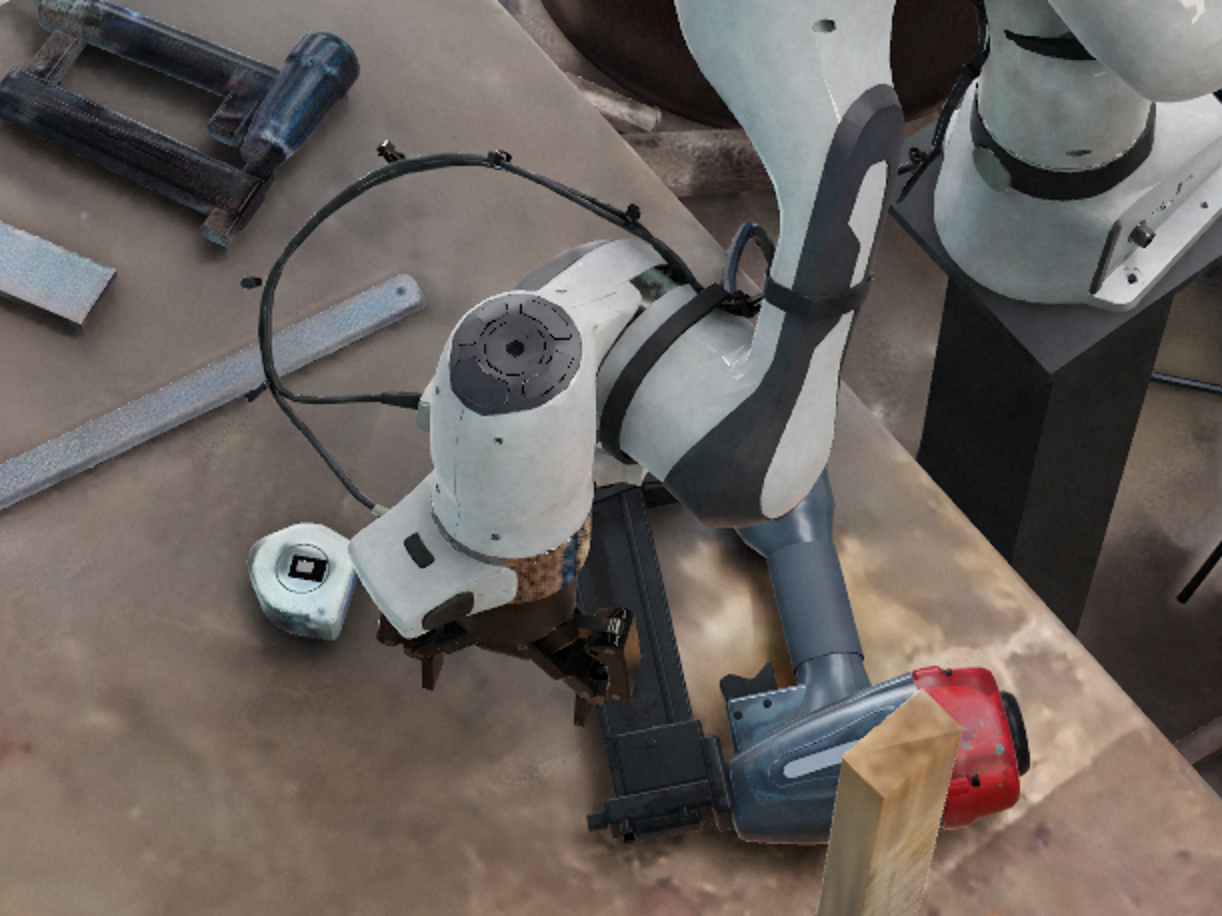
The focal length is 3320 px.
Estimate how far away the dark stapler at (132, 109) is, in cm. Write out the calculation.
True span ~ 21.5 cm
Opposite edges: (2, 81), (301, 145)
Span in the image = sqrt((301 - 2)**2 + (145 - 81)**2) = 306 px
Distance from the camera = focal length * true span / span in the image = 3320 * 21.5 / 306 = 233.3 cm
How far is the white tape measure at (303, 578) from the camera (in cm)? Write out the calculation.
True span ~ 7.1 cm
Opposite edges: (303, 524), (303, 636)
Span in the image = 636 - 524 = 112 px
Distance from the camera = focal length * true span / span in the image = 3320 * 7.1 / 112 = 210.5 cm
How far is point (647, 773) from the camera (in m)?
2.013
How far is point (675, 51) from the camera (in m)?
3.306
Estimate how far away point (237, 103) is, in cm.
226.7
